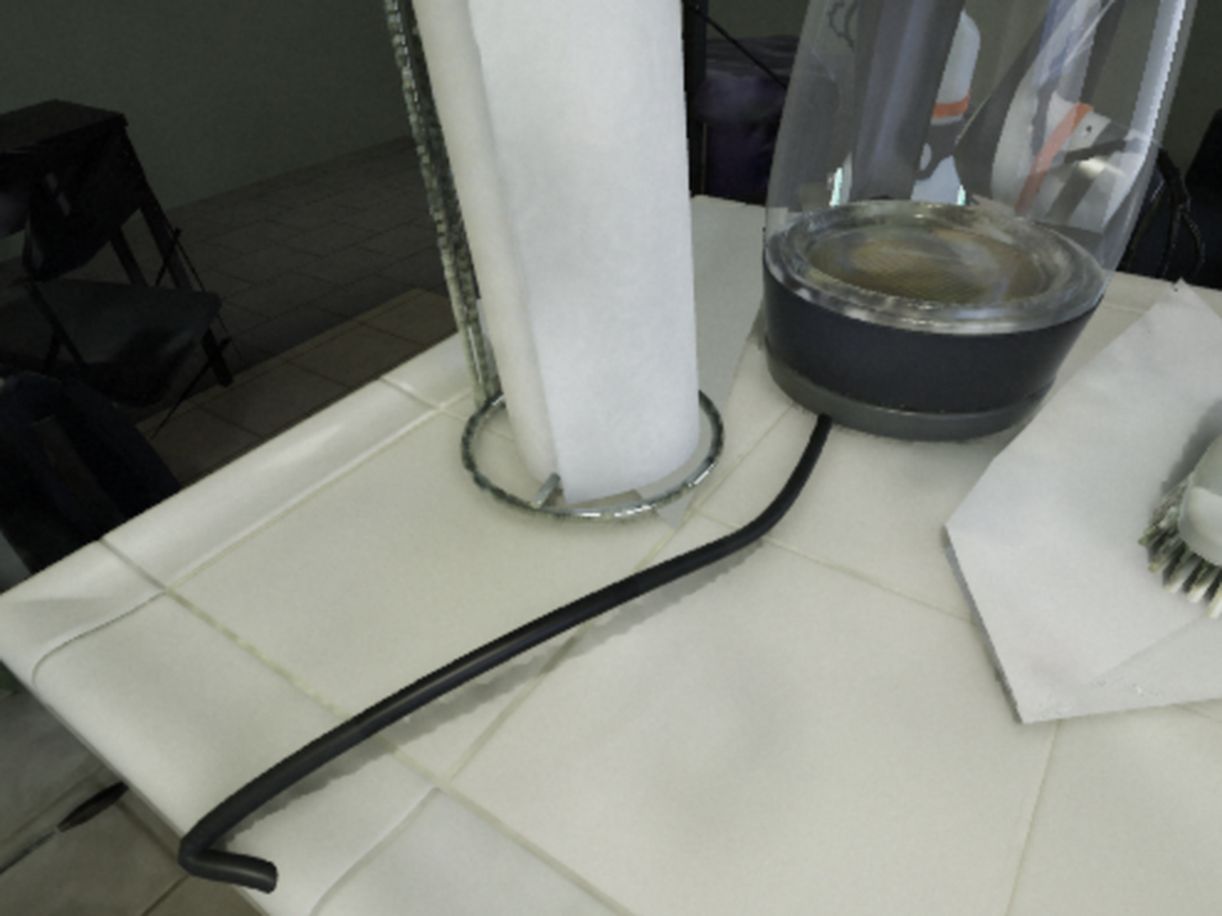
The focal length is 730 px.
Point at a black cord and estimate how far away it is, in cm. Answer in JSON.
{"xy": [240, 872], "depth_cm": 20.0}
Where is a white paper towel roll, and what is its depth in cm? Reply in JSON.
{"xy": [608, 127], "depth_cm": 22.7}
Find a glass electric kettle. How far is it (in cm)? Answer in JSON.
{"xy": [936, 53], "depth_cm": 25.2}
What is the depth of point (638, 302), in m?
0.27
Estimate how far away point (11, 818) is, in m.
1.20
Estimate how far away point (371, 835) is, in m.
0.21
